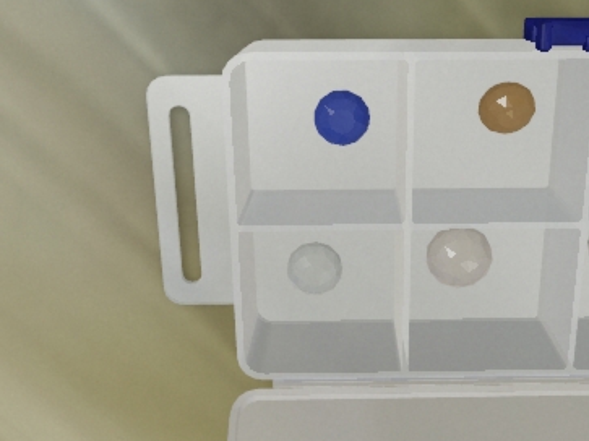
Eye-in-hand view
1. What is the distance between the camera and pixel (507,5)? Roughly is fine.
12 centimeters.
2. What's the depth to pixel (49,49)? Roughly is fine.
13 centimeters.
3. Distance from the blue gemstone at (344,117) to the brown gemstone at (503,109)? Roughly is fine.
3 centimeters.
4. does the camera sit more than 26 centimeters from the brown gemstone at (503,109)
No.
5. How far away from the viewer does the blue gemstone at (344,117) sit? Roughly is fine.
13 centimeters.
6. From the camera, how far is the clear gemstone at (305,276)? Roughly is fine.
14 centimeters.
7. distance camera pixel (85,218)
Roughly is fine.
15 centimeters.
